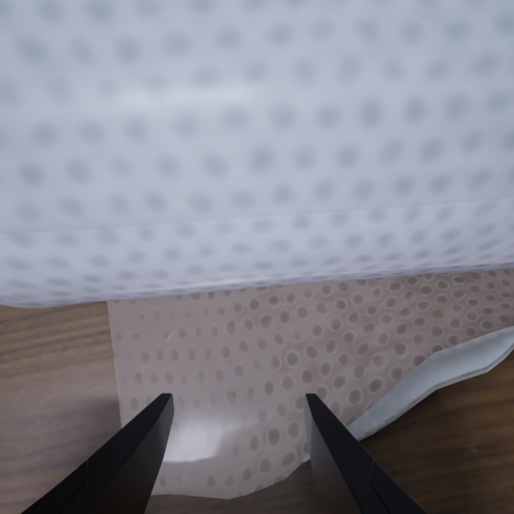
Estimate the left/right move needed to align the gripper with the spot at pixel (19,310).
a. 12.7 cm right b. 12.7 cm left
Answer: b
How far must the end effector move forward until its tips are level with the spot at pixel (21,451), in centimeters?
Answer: 1.0 cm
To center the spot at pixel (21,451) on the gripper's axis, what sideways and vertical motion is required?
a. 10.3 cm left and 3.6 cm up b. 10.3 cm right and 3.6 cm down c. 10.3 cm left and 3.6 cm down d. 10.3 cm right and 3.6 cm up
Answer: c
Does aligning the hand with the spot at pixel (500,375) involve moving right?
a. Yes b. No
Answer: a
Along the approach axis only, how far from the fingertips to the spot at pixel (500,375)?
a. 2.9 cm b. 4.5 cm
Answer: a
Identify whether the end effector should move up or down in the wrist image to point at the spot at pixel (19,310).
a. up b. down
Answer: a
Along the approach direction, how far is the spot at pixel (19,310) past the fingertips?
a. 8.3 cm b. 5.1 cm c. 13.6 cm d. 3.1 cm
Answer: b
